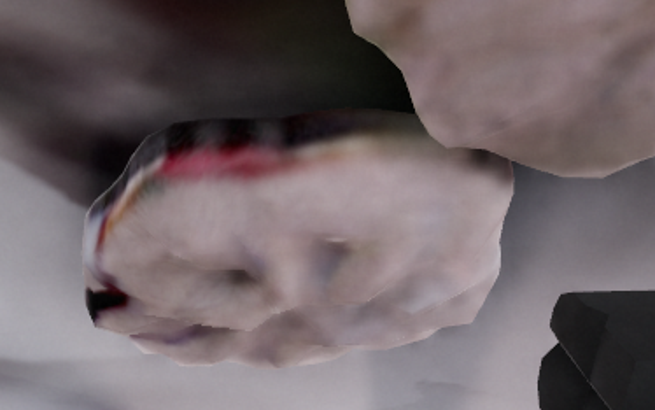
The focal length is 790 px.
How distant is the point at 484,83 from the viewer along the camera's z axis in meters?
0.085

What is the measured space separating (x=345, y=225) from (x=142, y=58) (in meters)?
0.034

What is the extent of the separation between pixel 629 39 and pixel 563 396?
0.129 feet

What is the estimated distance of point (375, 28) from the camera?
0.079 meters

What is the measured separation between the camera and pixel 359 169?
0.104 m

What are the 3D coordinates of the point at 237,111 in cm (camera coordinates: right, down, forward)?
(-1.3, -1.3, 11.1)

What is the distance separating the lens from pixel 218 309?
0.398ft

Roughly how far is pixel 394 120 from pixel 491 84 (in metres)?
0.025

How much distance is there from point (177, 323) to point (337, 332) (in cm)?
2.7

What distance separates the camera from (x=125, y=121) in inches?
4.32

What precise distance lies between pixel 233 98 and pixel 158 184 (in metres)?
0.016

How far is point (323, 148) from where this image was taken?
0.104m

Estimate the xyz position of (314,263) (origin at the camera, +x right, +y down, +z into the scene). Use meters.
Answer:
(-0.002, 0.009, 0.115)

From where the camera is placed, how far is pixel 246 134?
0.106m

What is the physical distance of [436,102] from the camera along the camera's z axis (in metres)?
0.088

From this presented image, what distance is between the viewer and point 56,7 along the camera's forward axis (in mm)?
91

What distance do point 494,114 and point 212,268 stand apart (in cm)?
4.5

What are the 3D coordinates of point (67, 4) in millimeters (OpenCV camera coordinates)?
(-30, -23, 91)
